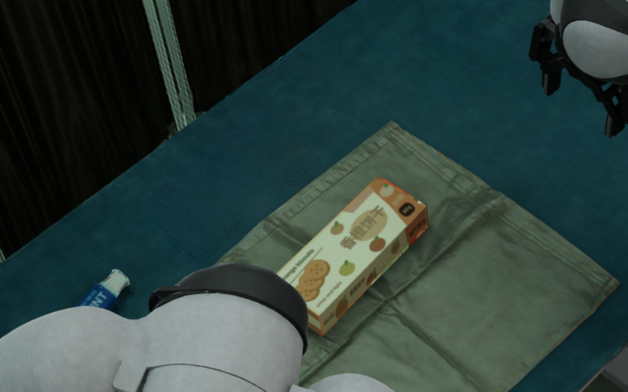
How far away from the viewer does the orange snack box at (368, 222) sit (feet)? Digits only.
5.5
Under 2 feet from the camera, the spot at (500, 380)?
No
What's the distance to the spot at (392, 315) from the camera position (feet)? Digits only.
5.3
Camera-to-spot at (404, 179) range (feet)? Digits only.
5.8
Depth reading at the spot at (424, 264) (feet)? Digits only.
5.5
